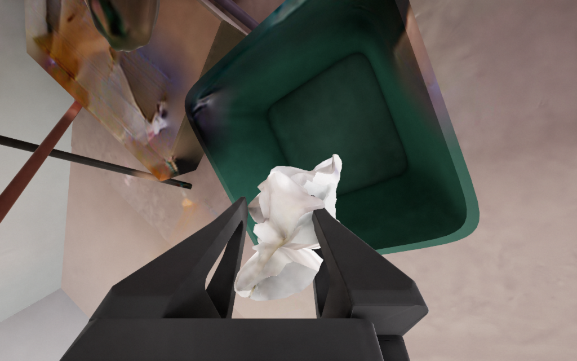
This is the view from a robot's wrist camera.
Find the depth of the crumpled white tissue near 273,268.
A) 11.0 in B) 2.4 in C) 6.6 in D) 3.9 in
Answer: D
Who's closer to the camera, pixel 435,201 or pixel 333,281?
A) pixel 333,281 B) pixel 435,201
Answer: A
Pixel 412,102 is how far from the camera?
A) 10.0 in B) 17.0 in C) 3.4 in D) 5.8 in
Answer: A
